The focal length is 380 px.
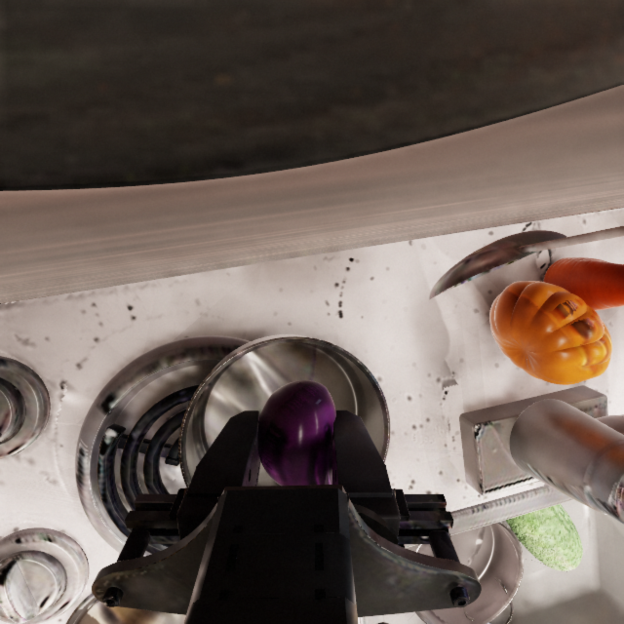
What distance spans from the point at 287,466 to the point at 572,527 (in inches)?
10.91

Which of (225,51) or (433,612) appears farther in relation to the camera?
(433,612)

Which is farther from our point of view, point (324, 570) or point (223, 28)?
point (223, 28)

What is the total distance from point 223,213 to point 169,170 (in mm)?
294

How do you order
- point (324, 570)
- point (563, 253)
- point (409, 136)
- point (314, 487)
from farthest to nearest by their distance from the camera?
point (409, 136) → point (563, 253) → point (314, 487) → point (324, 570)

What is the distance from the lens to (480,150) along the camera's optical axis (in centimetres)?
1.9

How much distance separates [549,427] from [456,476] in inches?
2.55

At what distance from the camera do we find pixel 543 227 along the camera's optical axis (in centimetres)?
22.9

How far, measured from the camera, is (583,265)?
20.8cm

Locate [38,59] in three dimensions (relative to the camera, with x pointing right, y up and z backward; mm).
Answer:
(-95, 88, -133)

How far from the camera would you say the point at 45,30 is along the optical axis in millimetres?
119

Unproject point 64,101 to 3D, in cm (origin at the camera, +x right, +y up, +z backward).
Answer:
(-10.6, 9.0, -16.4)

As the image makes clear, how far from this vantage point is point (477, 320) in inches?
8.99

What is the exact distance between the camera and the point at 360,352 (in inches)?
8.60

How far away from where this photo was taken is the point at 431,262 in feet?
0.721

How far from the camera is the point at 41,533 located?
0.196 meters

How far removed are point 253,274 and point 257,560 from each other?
0.150m
